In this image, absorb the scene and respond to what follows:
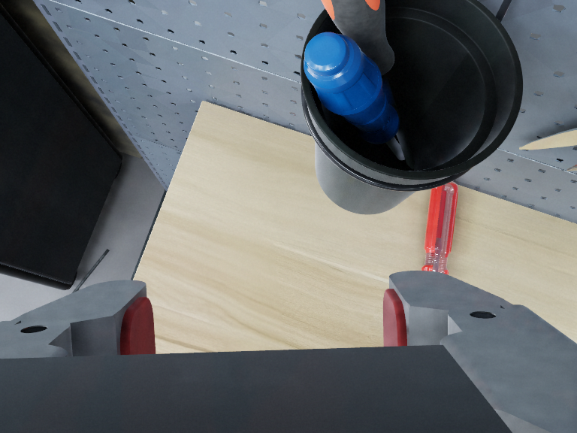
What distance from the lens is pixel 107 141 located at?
1020 millimetres

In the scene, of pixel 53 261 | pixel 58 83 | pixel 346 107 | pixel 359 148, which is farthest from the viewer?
pixel 53 261

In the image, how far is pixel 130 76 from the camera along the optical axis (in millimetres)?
545

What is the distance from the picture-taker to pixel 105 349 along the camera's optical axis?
150 mm

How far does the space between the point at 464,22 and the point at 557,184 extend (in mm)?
242

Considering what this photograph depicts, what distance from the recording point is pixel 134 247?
3.739 ft

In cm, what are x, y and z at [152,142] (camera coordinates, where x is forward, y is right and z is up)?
(74.4, -17.6, 9.6)

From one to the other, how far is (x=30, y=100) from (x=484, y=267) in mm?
585

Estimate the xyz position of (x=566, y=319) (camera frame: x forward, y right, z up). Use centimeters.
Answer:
(49.4, 23.9, -8.9)

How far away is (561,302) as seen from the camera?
1.633ft

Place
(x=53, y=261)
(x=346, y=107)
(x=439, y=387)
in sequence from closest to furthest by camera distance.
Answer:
(x=439, y=387)
(x=346, y=107)
(x=53, y=261)

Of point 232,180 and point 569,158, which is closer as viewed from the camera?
point 569,158

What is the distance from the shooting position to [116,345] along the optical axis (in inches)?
5.98

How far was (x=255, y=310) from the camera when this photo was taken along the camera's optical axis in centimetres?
49.1

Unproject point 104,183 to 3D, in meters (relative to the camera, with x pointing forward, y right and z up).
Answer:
(1.068, -0.341, 0.061)

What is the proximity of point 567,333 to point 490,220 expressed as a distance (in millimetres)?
114

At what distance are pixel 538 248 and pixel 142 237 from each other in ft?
2.680

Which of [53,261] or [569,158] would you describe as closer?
[569,158]

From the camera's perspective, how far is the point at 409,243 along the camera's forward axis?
506 mm

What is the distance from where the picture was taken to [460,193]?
1.697ft

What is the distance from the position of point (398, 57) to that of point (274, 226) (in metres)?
0.242
